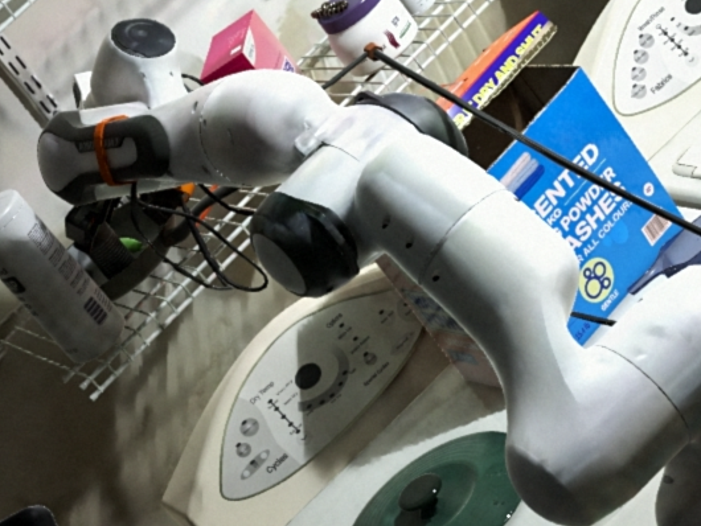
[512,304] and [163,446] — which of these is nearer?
[512,304]

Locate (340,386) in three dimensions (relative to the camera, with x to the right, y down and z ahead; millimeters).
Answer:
(-12, 150, 2403)

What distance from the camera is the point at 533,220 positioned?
1633 millimetres

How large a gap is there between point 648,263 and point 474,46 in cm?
62.2

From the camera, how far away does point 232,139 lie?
179.6 cm

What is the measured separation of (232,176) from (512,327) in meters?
0.369

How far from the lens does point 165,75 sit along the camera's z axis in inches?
81.55

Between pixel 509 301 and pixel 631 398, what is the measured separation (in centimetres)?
12.5

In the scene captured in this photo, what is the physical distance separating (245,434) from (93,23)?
1.921ft

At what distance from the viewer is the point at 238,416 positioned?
237.8 centimetres

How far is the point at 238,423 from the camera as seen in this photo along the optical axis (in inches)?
93.57

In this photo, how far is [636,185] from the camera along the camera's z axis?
2.300 m

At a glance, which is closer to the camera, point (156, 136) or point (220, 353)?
point (156, 136)

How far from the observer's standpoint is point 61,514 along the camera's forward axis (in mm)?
2591

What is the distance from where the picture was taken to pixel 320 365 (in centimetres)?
240.4

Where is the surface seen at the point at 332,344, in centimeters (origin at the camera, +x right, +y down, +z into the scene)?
(-2.2, 9.9, 241.1)

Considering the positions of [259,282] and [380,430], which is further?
[259,282]
